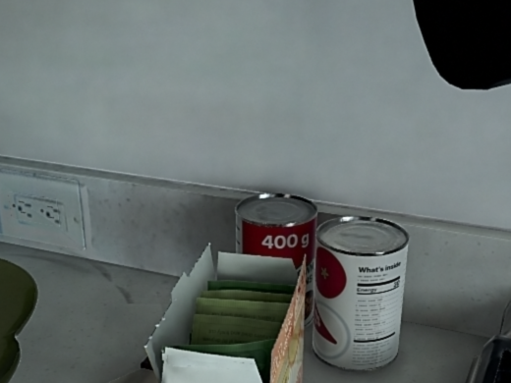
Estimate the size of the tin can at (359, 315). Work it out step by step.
Real size ≈ 13.5 cm
Endpoints: (357, 372), (363, 216)
Apparent size = √((363 - 357)² + (372 - 216)²) = 156 px
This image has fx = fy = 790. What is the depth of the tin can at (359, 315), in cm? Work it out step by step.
Distance = focal length · real size / apparent size = 790 · 13.5 / 156 = 68.4 cm
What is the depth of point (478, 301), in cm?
70.5
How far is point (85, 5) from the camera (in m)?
0.775
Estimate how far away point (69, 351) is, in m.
0.712
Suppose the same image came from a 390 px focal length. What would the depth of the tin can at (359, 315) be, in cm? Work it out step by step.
Distance = focal length · real size / apparent size = 390 · 13.5 / 156 = 33.8 cm
